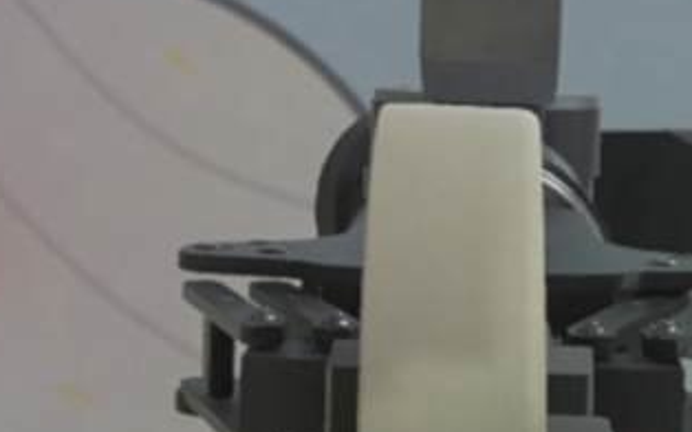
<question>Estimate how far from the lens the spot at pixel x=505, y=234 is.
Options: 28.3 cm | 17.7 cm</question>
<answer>17.7 cm</answer>
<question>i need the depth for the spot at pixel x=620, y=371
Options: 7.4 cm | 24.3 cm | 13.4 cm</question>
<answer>24.3 cm</answer>
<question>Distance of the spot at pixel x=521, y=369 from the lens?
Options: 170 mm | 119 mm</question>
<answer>170 mm</answer>
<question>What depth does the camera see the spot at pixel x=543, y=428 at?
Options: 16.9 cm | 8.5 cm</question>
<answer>16.9 cm</answer>
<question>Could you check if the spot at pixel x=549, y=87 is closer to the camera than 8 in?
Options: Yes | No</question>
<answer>No</answer>
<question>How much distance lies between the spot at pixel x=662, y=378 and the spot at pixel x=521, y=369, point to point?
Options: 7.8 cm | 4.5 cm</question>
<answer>7.8 cm</answer>
